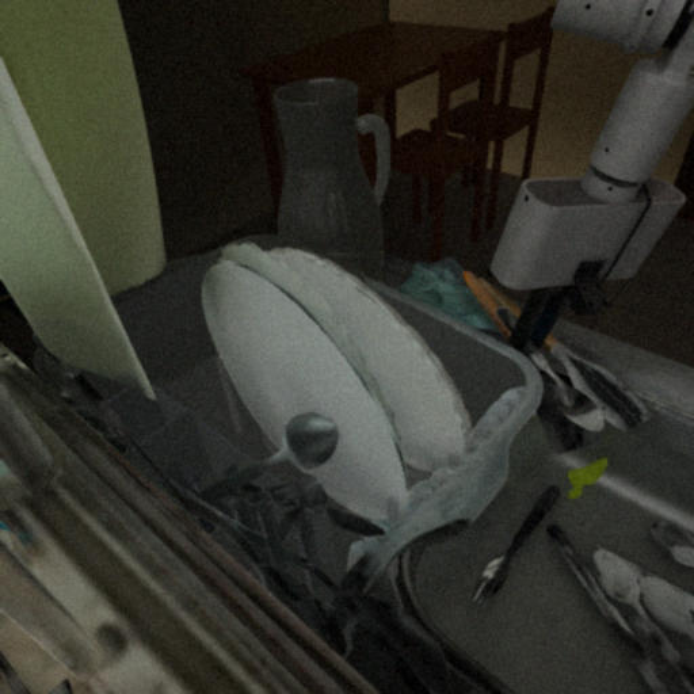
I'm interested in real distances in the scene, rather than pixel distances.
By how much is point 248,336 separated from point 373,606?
8.10 inches

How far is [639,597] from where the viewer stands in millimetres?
570

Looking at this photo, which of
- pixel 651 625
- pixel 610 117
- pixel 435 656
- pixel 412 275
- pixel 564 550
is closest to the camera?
pixel 435 656

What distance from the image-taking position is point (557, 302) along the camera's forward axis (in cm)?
55.8

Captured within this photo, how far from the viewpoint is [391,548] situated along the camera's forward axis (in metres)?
0.376

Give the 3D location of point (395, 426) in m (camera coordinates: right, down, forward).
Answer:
(0.034, 0.056, 0.383)

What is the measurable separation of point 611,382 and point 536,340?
0.115 m

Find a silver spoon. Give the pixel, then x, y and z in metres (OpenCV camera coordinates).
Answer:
(569, 397), at (0.226, 0.052, 0.546)

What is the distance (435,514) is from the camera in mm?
394

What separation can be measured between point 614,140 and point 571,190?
0.164 ft

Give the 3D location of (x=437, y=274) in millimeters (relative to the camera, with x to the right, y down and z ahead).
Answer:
(137, -110, 818)

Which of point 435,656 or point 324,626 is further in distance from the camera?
point 435,656

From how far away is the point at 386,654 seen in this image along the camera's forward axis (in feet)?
1.168

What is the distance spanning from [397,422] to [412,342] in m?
0.080

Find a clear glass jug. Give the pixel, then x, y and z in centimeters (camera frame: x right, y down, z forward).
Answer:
[316,128], at (-3.6, -25.6, 63.0)

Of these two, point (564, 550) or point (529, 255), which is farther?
point (564, 550)

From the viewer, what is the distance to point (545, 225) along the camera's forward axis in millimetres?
445

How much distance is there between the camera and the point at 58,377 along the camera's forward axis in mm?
523

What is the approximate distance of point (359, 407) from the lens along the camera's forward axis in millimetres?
360
